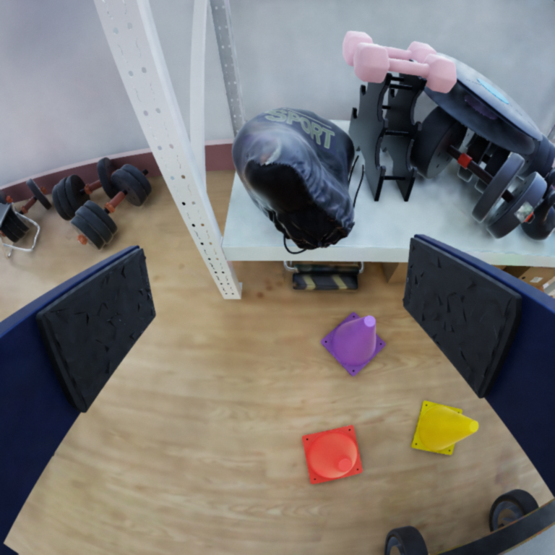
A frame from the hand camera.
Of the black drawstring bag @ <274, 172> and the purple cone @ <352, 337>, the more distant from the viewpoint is the purple cone.
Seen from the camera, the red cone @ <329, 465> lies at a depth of 46.8 centimetres.
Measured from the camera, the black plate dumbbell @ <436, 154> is 54.4 centimetres away.
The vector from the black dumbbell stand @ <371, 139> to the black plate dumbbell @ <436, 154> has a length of 15.8 centimetres.
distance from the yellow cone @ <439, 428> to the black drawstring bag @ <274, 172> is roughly 63.8 centimetres
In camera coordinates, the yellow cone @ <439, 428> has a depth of 52.1 centimetres.
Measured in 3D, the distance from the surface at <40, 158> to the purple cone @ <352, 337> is 147.7 centimetres.
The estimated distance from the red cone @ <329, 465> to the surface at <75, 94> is 133.8 centimetres.
